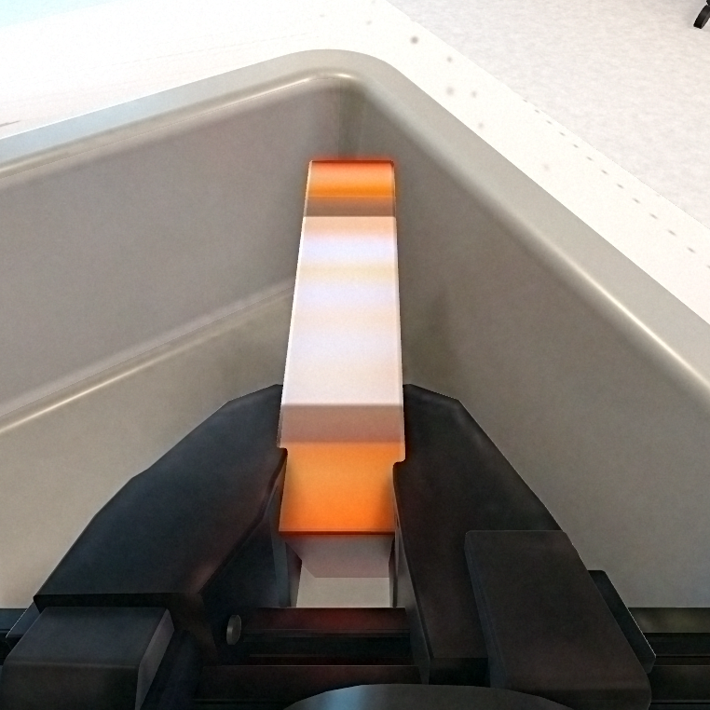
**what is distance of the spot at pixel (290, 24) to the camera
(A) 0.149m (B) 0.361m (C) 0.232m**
A

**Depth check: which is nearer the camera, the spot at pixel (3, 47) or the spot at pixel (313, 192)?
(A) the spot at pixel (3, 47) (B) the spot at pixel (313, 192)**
B

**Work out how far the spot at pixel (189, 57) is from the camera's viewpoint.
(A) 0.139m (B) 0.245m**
A

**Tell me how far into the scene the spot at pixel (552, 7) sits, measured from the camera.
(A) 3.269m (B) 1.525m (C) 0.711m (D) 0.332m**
B

